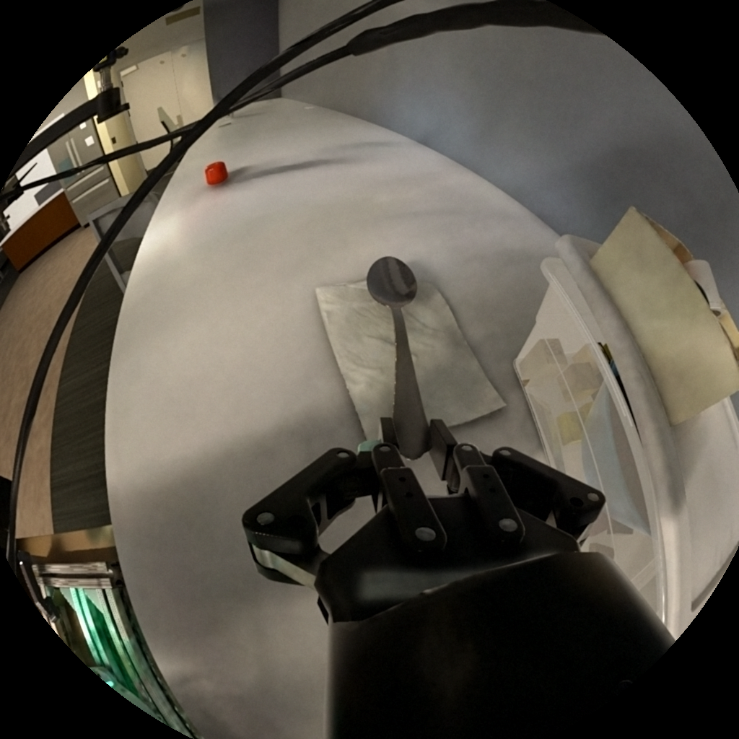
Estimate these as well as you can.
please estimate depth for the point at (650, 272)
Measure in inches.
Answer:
Maybe 4.2 in.
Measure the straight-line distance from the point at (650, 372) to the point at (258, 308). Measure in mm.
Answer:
Around 348 mm, point to point.
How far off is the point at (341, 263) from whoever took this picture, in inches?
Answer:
Roughly 12.7 in from the viewpoint.
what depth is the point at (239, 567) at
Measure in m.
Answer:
0.157 m, roughly.
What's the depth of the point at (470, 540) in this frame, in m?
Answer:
It's 0.069 m away.
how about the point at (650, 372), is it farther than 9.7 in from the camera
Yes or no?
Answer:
no
